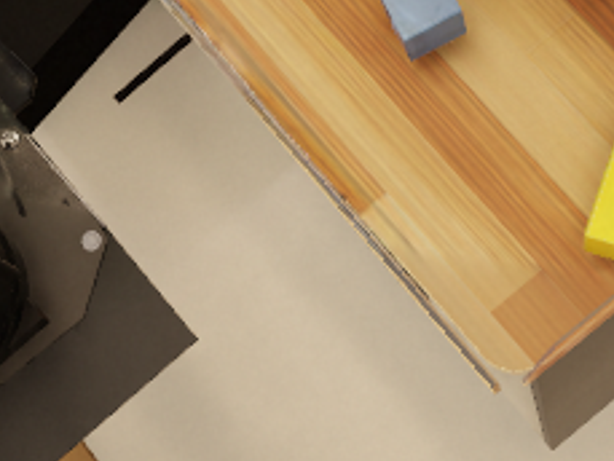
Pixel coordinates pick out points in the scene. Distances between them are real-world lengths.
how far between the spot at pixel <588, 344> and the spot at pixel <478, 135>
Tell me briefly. My estimate is 12.3 cm.
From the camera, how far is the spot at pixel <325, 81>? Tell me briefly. Depth: 66.0 cm.
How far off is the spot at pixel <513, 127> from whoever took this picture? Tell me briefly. I'd say 63.8 cm.
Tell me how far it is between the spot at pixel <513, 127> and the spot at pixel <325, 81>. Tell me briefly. Best guess: 9.2 cm.
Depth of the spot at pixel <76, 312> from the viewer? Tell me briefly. 63.1 cm from the camera.
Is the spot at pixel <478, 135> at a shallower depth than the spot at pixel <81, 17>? Yes.
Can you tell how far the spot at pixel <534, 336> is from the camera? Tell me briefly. That's 61.5 cm.
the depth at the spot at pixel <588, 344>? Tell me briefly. Depth: 68.2 cm.
